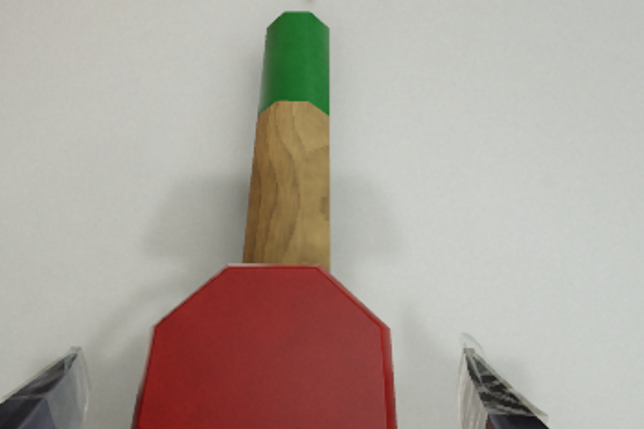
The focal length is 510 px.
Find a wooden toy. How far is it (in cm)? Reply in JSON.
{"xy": [280, 234], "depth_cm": 12.4}
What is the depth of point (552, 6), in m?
0.201
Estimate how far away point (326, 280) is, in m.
0.090
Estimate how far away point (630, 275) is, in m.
0.162
